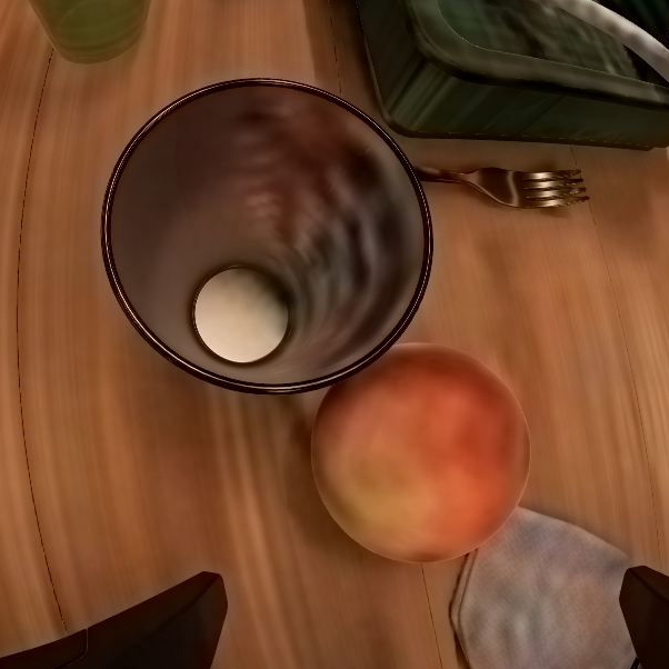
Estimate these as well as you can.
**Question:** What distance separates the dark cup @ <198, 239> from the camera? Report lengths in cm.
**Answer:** About 16.4 cm

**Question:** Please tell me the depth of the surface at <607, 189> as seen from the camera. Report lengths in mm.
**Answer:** About 270 mm

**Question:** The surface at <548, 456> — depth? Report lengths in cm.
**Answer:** About 22.3 cm

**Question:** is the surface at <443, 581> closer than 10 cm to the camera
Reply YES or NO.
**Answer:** NO

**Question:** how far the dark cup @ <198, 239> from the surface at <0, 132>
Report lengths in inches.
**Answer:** About 5.0 in

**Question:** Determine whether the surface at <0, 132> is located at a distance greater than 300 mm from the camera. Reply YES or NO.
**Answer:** NO

